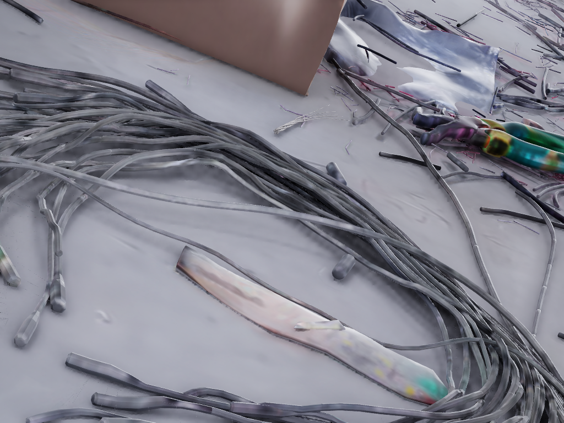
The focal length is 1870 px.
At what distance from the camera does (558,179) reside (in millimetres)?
1523

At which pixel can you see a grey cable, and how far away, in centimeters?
(475,242), 129.7 centimeters

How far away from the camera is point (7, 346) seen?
914 millimetres

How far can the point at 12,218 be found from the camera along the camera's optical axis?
3.434 feet

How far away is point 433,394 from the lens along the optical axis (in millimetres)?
1051

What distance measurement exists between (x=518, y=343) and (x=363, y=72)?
472 millimetres

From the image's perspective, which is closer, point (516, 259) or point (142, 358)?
point (142, 358)

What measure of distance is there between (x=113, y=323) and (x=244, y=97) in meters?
0.44

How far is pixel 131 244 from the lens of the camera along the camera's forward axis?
42.51 inches

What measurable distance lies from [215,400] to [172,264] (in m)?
0.15

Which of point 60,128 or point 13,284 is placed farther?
point 60,128

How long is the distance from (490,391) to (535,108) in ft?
2.10

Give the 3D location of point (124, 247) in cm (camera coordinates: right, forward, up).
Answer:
(-9.1, 107.2, -2.0)

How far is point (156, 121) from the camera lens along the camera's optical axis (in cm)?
119.6

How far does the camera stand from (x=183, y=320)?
3.338ft

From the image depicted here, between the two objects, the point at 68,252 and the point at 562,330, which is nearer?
the point at 68,252

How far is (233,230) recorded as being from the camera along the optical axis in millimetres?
1159

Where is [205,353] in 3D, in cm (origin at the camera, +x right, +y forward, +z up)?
(-4.1, 99.2, -7.5)
